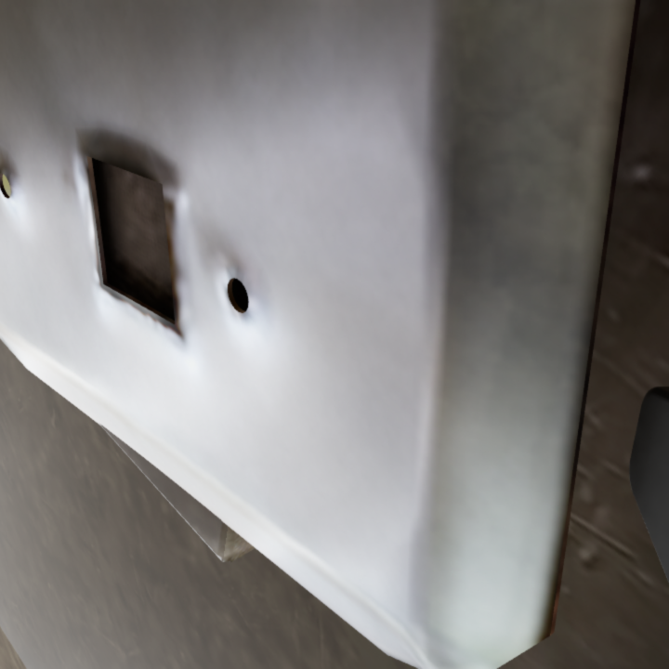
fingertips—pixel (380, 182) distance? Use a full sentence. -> The straight-line distance between the gripper tips and pixel (380, 182) is 2.9 centimeters.
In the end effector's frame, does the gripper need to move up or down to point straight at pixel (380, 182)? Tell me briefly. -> Go up.
